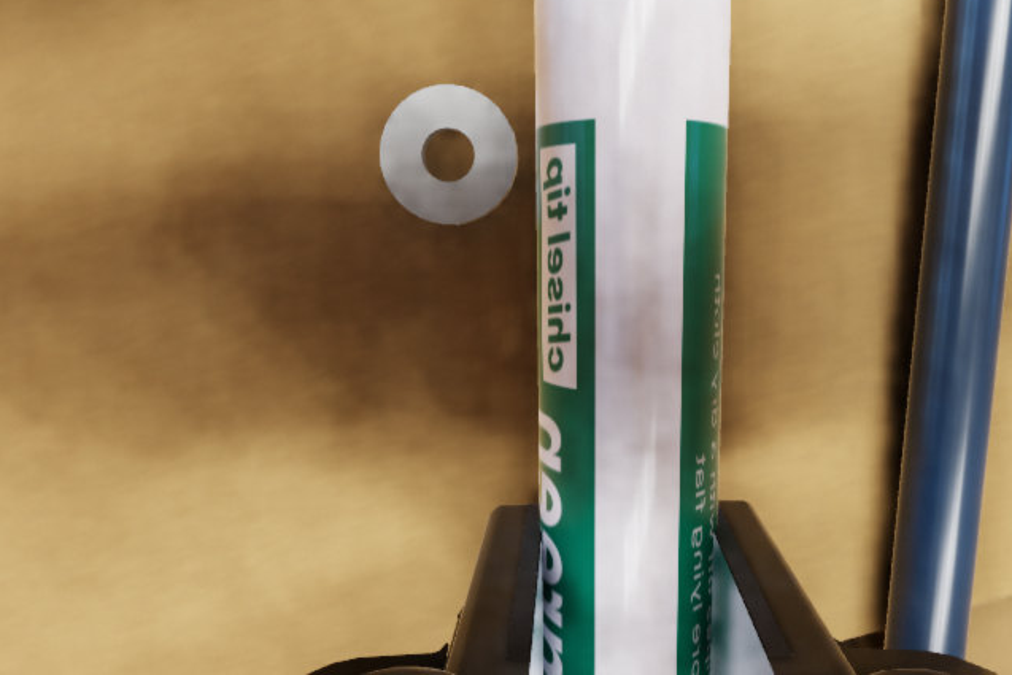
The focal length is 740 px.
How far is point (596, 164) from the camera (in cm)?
6.4
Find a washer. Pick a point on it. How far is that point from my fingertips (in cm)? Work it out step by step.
Where the fingertips would meet: pixel (624, 579), depth ~ 8.7 cm
Washer: pixel (440, 115), depth ~ 9.6 cm
Forward = object depth - fingertip depth = 9.6 - 8.7 = 0.9 cm
Right of the fingertips ~ -2.4 cm
Down from the fingertips ~ -5.7 cm
Straight-line distance = sqrt(forward**2 + right**2 + down**2) = sqrt(0.9**2 + (-2.4)**2 + (-5.7)**2) = 6.2 cm
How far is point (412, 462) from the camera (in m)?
0.103
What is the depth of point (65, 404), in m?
0.102
